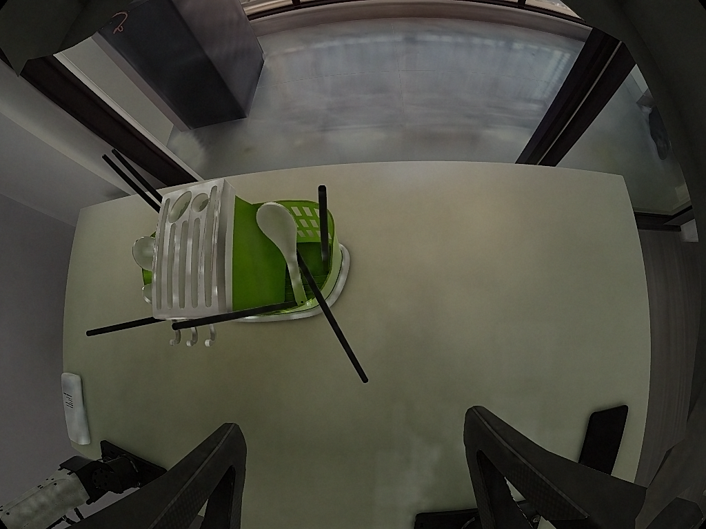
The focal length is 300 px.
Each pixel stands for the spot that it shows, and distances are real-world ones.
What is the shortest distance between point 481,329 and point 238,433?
0.35m

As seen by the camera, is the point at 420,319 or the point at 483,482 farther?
the point at 420,319

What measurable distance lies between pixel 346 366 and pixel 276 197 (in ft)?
0.89

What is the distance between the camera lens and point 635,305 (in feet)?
1.09

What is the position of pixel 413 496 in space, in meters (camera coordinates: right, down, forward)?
(0.084, 0.325, 0.325)

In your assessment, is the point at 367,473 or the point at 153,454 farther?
the point at 153,454

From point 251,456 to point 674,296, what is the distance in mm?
1899

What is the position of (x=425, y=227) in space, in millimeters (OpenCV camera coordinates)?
(101, -51, 408)

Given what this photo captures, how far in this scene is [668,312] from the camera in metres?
0.89

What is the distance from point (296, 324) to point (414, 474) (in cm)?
26.8

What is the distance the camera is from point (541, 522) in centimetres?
27.8

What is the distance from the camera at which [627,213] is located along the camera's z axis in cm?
36.6

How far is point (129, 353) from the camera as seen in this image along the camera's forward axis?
42.7 cm

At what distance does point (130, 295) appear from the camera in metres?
0.45

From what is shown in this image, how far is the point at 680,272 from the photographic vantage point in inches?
36.03

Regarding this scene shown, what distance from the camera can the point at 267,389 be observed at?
386 millimetres

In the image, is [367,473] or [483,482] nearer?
[483,482]
